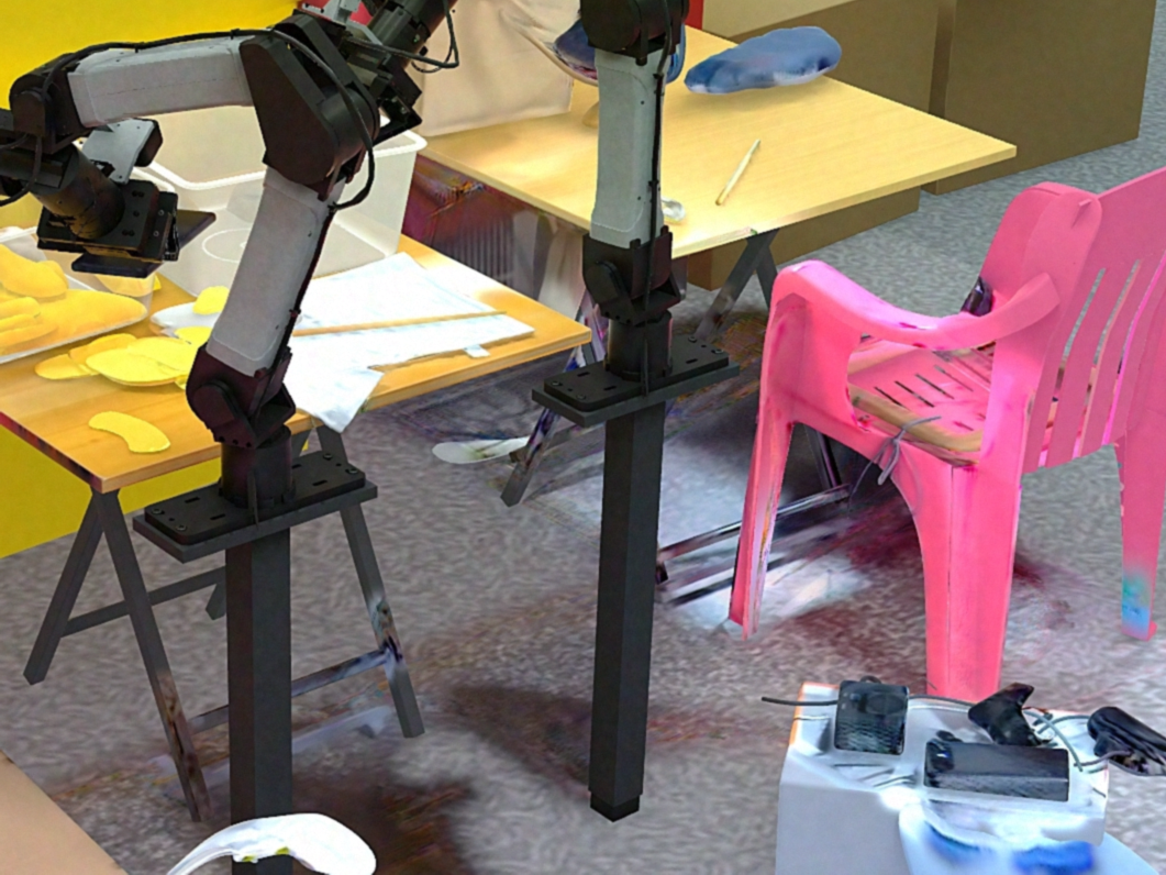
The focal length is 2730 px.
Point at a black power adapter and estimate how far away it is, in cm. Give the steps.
Position in the image: (857, 715)
Edge pixels: (836, 714), (906, 721)
Apparent size = sqrt((906 - 836)^2 + (721 - 714)^2) = 70 px
Real size: about 7.0 cm
Distance from the camera = focal length * real size / apparent size = 2730 * 7.0 / 70 = 273.0 cm
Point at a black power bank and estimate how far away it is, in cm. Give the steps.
Position in the image: (1010, 766)
Edge pixels: (924, 763), (1069, 775)
Apparent size = sqrt((1069 - 924)^2 + (775 - 763)^2) = 145 px
Real size: about 14.2 cm
Distance from the camera = focal length * real size / apparent size = 2730 * 14.2 / 145 = 267.4 cm
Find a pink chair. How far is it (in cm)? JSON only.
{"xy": [815, 353], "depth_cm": 317.2}
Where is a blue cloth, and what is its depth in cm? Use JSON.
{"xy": [799, 66], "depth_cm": 348.4}
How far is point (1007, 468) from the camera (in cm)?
305.8
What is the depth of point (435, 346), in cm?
282.0
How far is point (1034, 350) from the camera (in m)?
2.968
